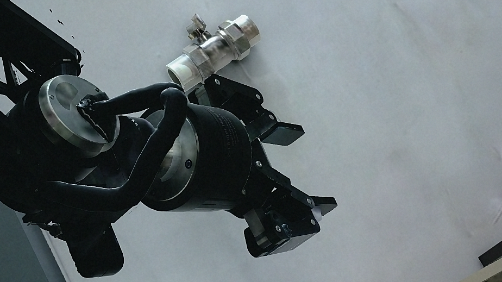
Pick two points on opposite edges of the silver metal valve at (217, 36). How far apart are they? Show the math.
Real span ~ 9.9 cm
Edge pixels: (166, 69), (248, 17)
Apparent span = sqrt((248 - 166)**2 + (69 - 17)**2) = 97 px
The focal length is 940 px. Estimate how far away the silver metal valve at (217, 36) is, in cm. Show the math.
Depth = focal length * real span / apparent span = 940 * 9.9 / 97 = 95.9 cm
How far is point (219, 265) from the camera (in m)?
0.875
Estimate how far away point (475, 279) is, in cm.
69.5
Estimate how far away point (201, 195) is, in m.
0.614
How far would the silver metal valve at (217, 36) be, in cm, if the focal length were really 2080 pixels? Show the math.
Depth = focal length * real span / apparent span = 2080 * 9.9 / 97 = 212.3 cm
